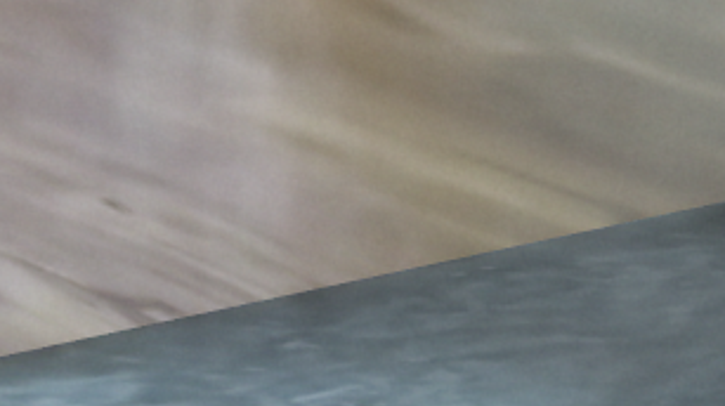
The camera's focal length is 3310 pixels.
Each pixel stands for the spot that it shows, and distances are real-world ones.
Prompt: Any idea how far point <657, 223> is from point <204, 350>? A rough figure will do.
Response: 1 foot

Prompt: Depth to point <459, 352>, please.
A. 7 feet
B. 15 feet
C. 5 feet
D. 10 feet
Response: C.

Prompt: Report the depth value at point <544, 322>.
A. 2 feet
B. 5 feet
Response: B.

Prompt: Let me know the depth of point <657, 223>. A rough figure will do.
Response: 5 feet

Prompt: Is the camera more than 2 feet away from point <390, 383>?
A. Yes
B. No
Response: A.

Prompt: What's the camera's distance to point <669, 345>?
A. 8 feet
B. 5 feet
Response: B.

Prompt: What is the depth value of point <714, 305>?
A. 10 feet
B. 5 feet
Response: B.

